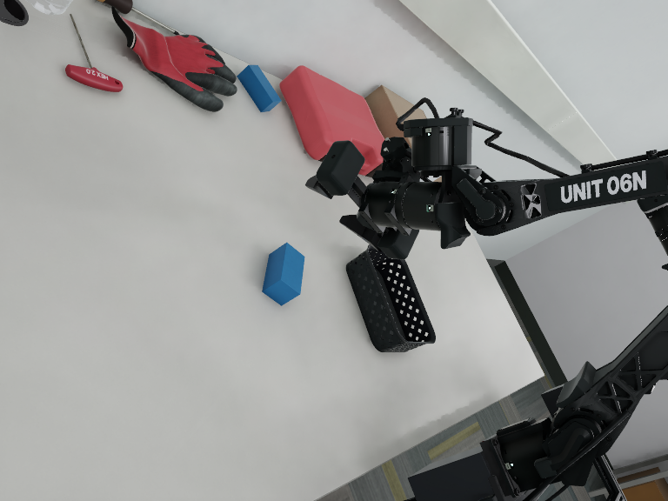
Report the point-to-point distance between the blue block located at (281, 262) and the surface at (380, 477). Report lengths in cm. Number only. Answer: 147.9
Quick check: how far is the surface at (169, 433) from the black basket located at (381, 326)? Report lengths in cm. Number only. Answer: 46.4
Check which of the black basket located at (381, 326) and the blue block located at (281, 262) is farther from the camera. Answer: black basket
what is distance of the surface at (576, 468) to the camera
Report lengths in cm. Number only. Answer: 56.7
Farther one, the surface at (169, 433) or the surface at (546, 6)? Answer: surface at (546, 6)
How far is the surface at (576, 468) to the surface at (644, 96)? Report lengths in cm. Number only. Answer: 209.6
